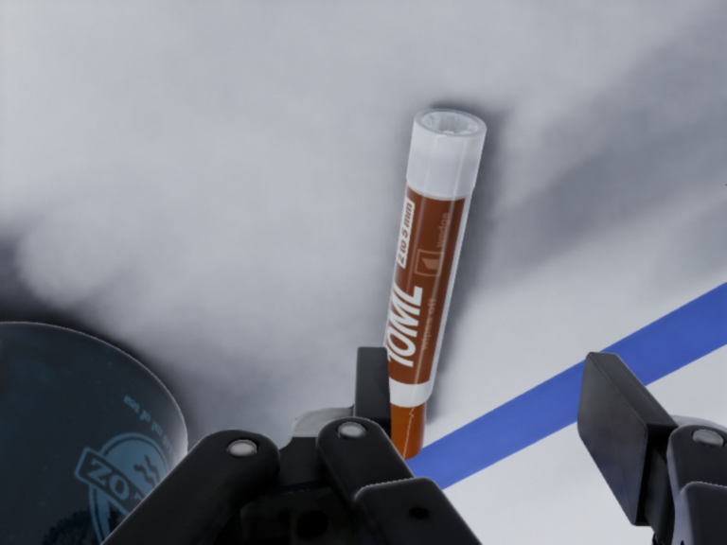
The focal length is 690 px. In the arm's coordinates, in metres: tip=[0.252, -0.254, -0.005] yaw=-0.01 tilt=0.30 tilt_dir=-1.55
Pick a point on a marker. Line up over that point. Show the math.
Marker: pixel (412, 364)
Going straight down, the gripper lands at: (459, 271)
Offset right in the picture: about -0.015 m
Offset up in the picture: about -0.021 m
Picture right, in the arm's axes = (cos(yaw), sin(yaw)) = (cos(-0.01), sin(-0.01)) = (1.000, -0.010)
Picture up, in the arm's axes = (-sin(yaw), cos(yaw)) = (0.010, 1.000)
Move = offset right * picture right + offset up * picture up = -0.015 * (1.000, -0.010) + (-0.021) * (0.010, 1.000) = (-0.015, -0.021) m
Goal = tip + move = (0.252, -0.254) + (-0.015, -0.021) = (0.237, -0.275) m
Length of the move = sqrt((-0.015)^2 + (-0.021)^2) = 0.026 m
Lined up before the move (within 0.02 m)? 0.026 >= 0.02, so no
